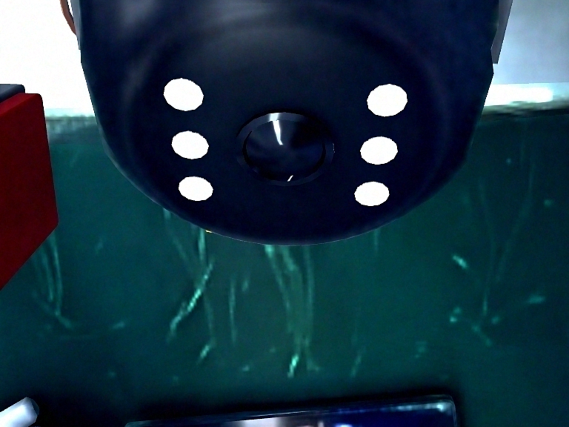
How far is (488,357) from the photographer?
31.0 centimetres

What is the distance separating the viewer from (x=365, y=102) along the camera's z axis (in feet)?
0.356

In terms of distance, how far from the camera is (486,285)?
0.993 feet

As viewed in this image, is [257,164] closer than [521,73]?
Yes

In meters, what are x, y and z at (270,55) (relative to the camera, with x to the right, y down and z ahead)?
(-0.002, -0.025, 0.102)

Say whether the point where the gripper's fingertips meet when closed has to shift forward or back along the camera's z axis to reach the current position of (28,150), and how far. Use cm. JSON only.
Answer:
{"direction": "back", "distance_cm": 1.8}

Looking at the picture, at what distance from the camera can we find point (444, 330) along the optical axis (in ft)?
1.015

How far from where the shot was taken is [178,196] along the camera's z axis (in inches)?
5.02

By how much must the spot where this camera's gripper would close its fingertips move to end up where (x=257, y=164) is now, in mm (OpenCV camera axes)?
(-11, 2, 11)

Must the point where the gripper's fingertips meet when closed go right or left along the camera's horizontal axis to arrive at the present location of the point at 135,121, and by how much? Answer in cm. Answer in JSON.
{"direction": "left", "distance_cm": 3.2}

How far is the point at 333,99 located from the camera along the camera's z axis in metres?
0.108

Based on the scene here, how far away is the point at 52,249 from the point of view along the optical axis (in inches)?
12.52

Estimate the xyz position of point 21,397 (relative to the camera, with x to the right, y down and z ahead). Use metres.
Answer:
(-0.138, 0.097, 0.338)

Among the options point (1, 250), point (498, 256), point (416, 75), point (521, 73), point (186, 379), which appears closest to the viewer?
point (1, 250)

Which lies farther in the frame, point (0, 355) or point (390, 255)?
point (0, 355)

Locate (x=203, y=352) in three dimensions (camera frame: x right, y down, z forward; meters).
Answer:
(-0.041, 0.070, 0.323)

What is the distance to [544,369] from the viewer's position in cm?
30.9

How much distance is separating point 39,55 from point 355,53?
0.233 m

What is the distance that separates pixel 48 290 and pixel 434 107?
264mm

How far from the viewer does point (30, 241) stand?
9.2cm

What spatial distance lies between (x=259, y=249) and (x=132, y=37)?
21.0 cm

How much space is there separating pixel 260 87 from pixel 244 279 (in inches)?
8.39

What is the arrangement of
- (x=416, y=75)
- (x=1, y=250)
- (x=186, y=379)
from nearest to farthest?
(x=1, y=250), (x=416, y=75), (x=186, y=379)

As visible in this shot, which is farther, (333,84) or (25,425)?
(25,425)

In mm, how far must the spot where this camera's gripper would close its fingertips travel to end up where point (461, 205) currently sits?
202

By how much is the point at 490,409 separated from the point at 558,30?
0.589 ft
